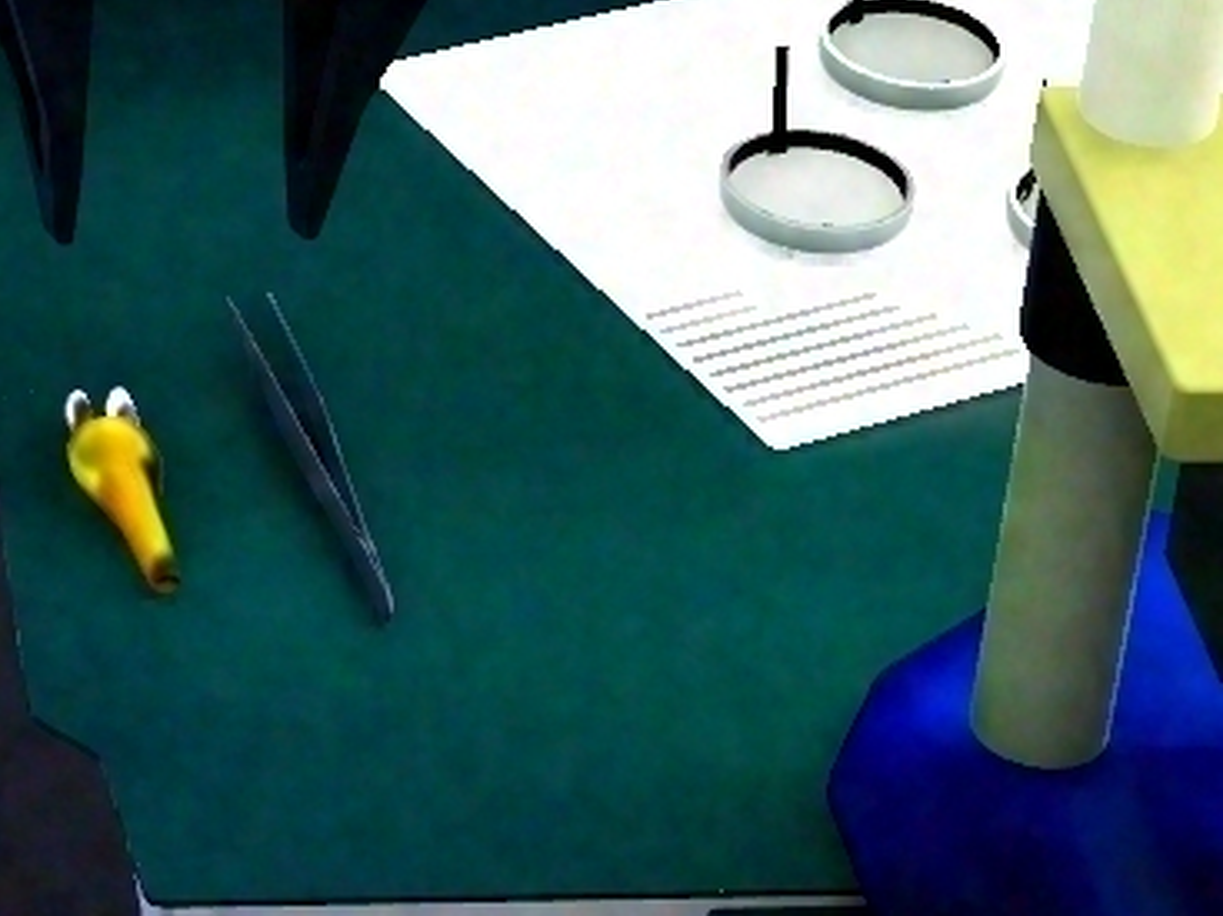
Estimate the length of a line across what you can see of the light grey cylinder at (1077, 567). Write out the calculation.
Physical size: about 2.9 cm
Endpoints: (997, 554), (1136, 577)
Size in pixels = sqrt((1136 - 997)^2 + (577 - 554)^2) = 141 px
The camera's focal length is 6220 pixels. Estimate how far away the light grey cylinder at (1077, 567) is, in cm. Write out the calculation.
Distance from the camera = focal length * physical size / size in pixels = 6220 * 2.9 / 141 = 127.9 cm
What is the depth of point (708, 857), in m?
1.29
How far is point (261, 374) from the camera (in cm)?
142.0
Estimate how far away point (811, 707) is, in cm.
133.6
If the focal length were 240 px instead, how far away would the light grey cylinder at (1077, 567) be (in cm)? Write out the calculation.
Distance from the camera = focal length * physical size / size in pixels = 240 * 2.9 / 141 = 4.9 cm
